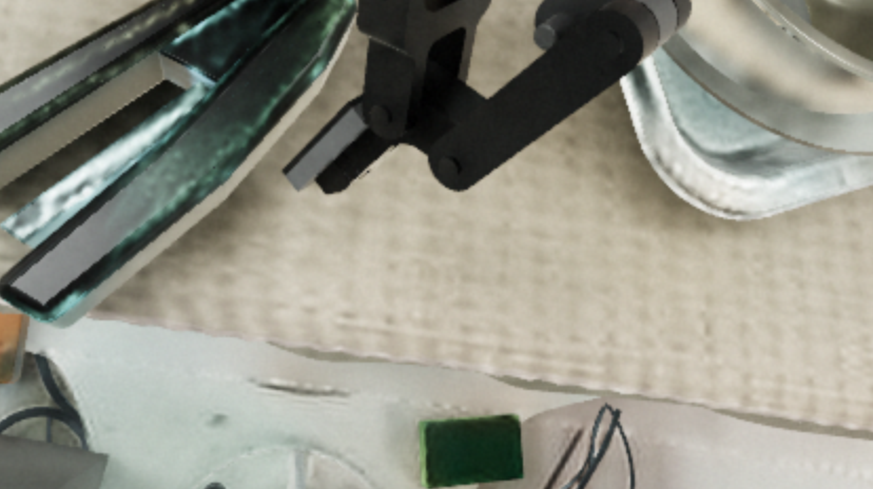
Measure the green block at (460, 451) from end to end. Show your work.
True size ~ 11.4 cm
Opposite edges: (419, 454), (522, 447)
Apparent size = sqrt((522 - 419)**2 + (454 - 447)**2) = 103 px
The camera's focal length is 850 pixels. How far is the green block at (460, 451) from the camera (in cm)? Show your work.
Depth = focal length * true size / apparent size = 850 * 11.4 / 103 = 94.1 cm
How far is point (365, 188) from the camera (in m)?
0.26
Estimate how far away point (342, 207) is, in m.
0.26
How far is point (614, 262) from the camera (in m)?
0.28
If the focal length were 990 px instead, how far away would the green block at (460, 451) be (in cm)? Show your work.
Depth = focal length * true size / apparent size = 990 * 11.4 / 103 = 109.6 cm
